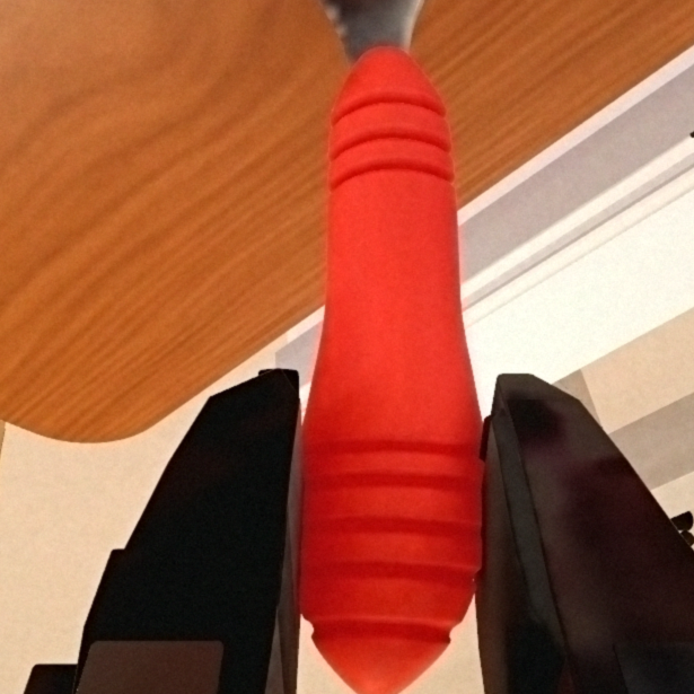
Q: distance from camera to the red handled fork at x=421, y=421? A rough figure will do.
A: Approximately 9 cm
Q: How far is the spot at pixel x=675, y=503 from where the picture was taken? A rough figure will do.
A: Approximately 42 cm
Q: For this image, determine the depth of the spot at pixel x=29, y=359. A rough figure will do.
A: Approximately 27 cm
